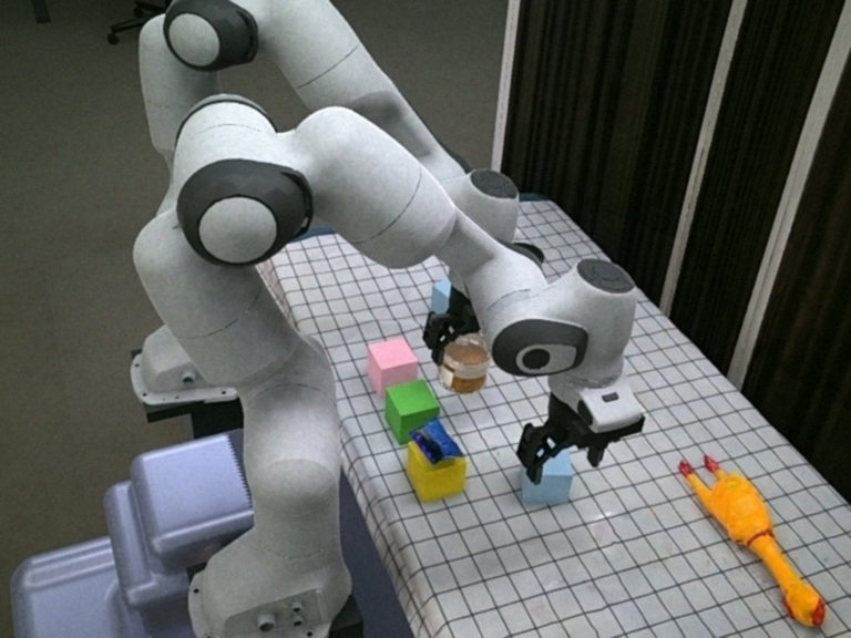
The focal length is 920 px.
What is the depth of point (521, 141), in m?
2.173
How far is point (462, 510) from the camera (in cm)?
144.6
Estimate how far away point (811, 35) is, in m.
1.614
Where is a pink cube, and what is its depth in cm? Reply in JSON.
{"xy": [385, 371], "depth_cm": 159.6}
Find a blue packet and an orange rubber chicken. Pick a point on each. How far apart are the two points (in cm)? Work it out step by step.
Blue packet: at (434, 435), depth: about 143.1 cm
Orange rubber chicken: at (744, 520), depth: about 139.9 cm
Difference across the image: about 48.3 cm
Depth difference = 143.1 - 139.9 = 3.2 cm
Straight-line distance = sqrt(difference across the image^2 + depth difference^2) = sqrt(48.3^2 + 3.2^2) = 48.4 cm
